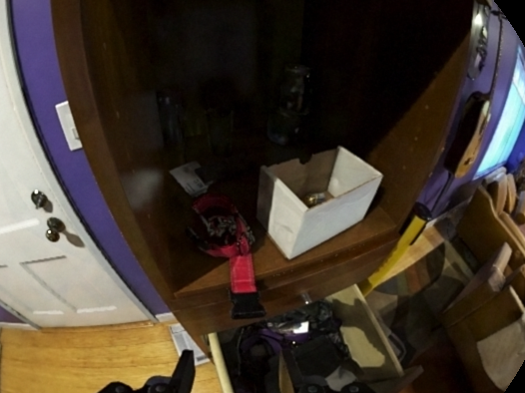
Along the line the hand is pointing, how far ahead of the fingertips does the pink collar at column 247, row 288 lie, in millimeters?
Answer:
104 millimeters
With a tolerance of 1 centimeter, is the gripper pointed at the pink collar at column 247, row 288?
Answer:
no
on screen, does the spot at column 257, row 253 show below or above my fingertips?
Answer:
above
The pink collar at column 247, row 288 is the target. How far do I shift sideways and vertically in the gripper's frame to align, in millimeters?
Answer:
right by 9 millimeters, up by 18 millimeters
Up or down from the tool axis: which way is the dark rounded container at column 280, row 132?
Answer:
up
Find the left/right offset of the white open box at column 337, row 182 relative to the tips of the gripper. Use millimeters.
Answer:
right by 153 millimeters
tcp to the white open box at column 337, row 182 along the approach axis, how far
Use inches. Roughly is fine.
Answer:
8 inches
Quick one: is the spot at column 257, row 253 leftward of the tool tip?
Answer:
no
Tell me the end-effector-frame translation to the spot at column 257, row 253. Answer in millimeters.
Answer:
right by 22 millimeters, up by 49 millimeters, forward by 144 millimeters
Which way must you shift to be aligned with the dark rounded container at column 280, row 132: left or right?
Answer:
right
